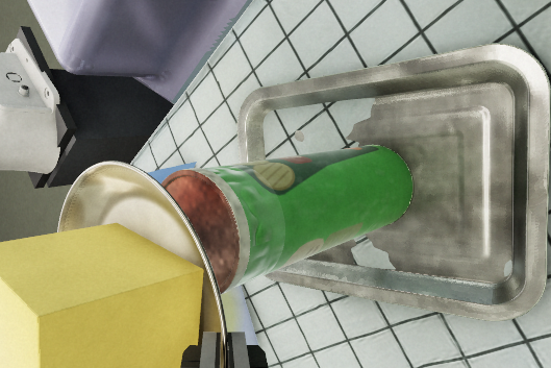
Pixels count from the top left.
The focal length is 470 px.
In the left-right direction, the metal tray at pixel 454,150 is displaced from the claw by 167 mm to the right.
From the current fingertip position, the green can at pixel 361,185 is reached by moving 91 mm to the right, 40 mm up and 145 mm forward.
Along the tool axis, the metal tray sits beyond the tool tip by 181 mm.
In gripper coordinates, the vertical delta from the gripper's pointing axis to the metal tray is 58 mm up.
